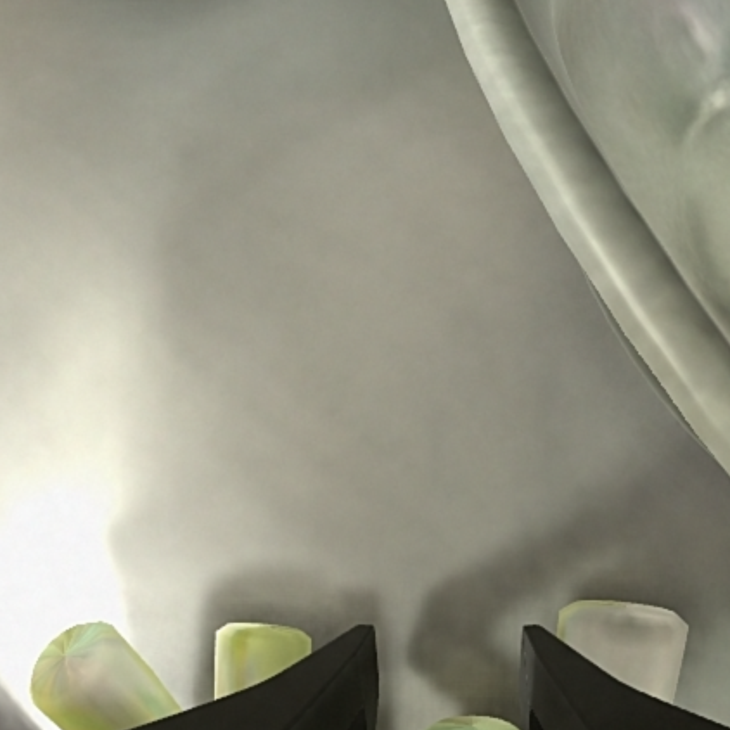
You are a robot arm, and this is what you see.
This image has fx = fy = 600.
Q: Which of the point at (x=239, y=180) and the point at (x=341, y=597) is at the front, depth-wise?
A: the point at (x=341, y=597)
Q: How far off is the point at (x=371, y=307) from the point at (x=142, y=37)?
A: 10.7 centimetres
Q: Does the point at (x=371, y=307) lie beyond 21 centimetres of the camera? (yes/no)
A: no
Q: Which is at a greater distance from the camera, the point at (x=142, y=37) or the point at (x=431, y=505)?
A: the point at (x=142, y=37)
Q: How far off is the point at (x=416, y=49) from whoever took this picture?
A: 12.9 centimetres
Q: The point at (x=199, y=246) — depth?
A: 12.6 centimetres
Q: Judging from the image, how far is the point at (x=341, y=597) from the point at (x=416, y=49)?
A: 12.0 centimetres
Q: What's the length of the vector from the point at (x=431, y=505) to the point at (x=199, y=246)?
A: 7.2 centimetres
